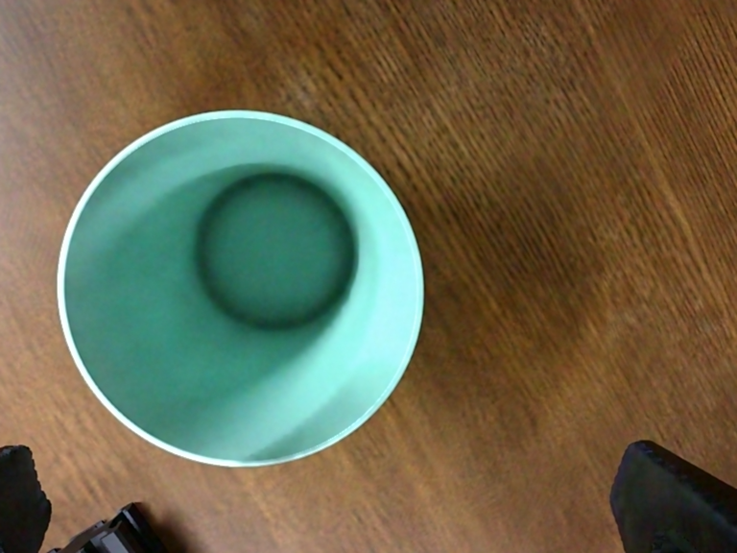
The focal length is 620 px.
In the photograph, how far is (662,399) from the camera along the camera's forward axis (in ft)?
0.763

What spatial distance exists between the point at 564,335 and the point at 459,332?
0.039m

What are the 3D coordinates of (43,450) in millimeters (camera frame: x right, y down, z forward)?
(-115, 62, 219)

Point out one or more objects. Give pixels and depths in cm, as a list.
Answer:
- mint green cup [193,309]: 19.4 cm

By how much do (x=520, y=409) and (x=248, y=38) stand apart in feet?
0.528

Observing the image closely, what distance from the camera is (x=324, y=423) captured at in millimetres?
144

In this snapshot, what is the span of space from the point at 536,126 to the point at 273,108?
0.296ft

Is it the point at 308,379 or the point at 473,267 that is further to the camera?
the point at 473,267

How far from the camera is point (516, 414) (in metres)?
0.229

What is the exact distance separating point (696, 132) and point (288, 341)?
6.27 inches

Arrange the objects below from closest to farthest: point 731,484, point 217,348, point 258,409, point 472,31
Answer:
point 258,409 → point 217,348 → point 472,31 → point 731,484

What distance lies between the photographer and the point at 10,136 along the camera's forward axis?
0.664ft

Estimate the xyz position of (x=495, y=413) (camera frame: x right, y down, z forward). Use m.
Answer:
(0.047, 0.050, 0.229)

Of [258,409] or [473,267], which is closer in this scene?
[258,409]

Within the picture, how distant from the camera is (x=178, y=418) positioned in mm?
145

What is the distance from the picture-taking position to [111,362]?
141 millimetres

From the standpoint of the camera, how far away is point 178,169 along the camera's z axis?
0.509 feet

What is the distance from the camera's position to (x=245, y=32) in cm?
20.3
